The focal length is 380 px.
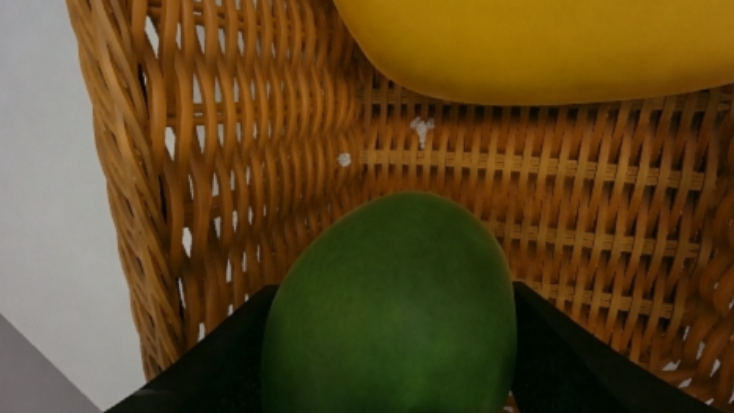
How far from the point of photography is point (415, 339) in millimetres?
75

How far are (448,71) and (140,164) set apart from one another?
0.07m

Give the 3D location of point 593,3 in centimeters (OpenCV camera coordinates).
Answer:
(4.3, -3.9, 6.8)

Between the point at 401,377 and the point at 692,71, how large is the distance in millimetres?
84

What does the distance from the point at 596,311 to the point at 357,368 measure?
10.2cm

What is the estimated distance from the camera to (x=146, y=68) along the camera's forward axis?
0.09m

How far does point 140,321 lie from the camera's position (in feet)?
0.34

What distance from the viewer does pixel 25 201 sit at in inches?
10.56

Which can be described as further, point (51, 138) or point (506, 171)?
point (51, 138)

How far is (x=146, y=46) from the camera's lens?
0.09 meters

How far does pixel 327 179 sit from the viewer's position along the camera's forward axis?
14.1cm

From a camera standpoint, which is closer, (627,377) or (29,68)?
(627,377)

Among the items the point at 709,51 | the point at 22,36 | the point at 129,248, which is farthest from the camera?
the point at 22,36

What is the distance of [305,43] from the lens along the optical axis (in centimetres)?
12.1

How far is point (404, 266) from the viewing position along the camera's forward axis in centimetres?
7.9

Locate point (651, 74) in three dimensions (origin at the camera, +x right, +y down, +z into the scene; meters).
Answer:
(0.059, -0.027, 0.074)

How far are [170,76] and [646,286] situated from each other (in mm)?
159
